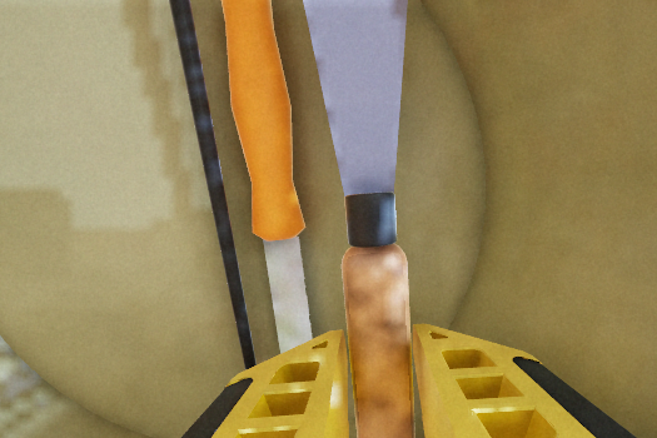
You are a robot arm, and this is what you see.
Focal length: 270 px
Query: Relative to the gripper, is the orange knife at 279,230 on the left?
A) Yes
B) No
Result: A)
Query: From where this photo was taken, how far away is the black chopstick?
A) 0.106 metres
B) 0.071 metres
Result: A)
Query: On the wrist camera, does the arm need to shift up or down to be pointed dead at the orange knife at 279,230?
A) down
B) up
Result: B)
Query: What's the lateral misalignment of the black chopstick relative to the jaws?
A) left: 0.060 metres
B) right: 0.060 metres
Result: A)
Query: How much up or down, in tool terms, separates the jaws' aim from the black chopstick?
A) down: 0.027 metres
B) up: 0.027 metres
Result: B)
Query: What is the projected distance from the fingertips to the orange knife at 279,230 along the approach direction?
A) 0.055 metres
B) 0.030 metres
Result: B)
